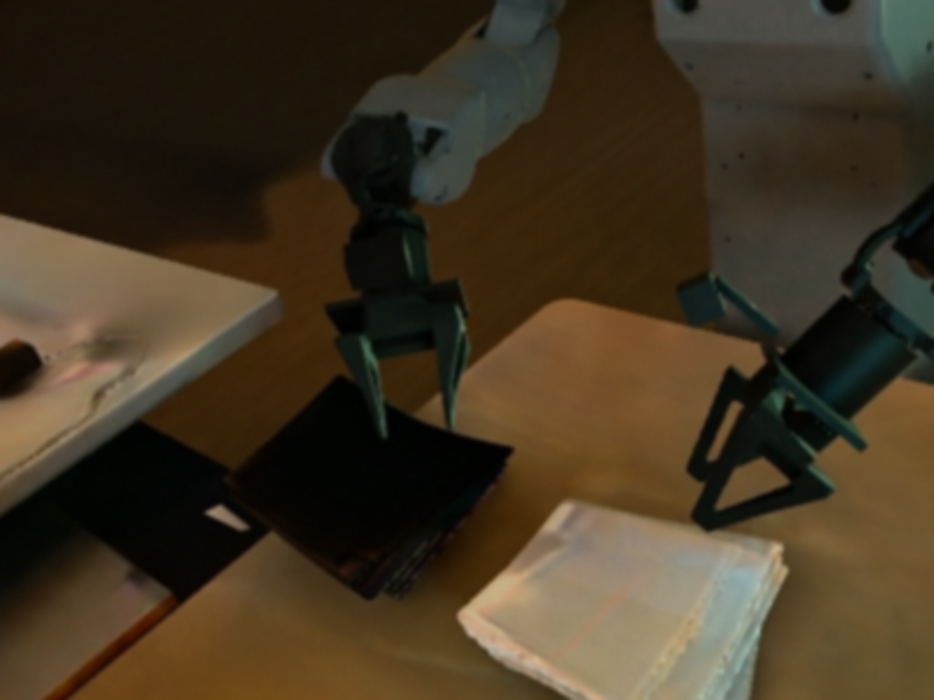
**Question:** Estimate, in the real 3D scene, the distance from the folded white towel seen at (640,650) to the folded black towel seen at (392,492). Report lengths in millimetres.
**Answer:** My estimate is 222 mm.

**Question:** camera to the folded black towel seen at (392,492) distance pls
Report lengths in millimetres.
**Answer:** About 759 mm from the camera.

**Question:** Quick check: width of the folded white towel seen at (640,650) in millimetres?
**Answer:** About 159 mm across.

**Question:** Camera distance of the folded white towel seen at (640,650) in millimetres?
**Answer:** Looks like 619 mm.

